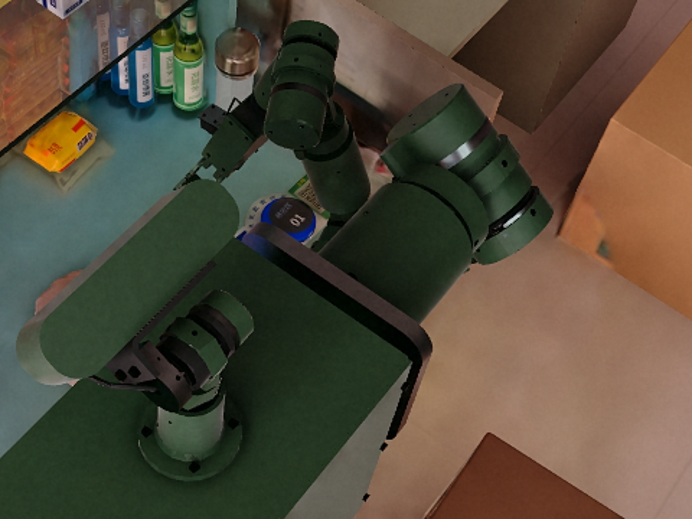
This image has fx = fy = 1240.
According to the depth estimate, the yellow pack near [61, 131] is 6.1 ft from the camera.
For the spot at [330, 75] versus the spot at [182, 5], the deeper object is the spot at [182, 5].
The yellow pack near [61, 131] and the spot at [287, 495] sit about 3.7 ft from each other.
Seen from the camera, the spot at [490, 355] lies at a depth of 8.0 ft.
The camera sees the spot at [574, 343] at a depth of 8.2 ft.
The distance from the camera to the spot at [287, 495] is 2.8 ft.
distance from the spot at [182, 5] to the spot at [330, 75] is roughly 1.8 ft
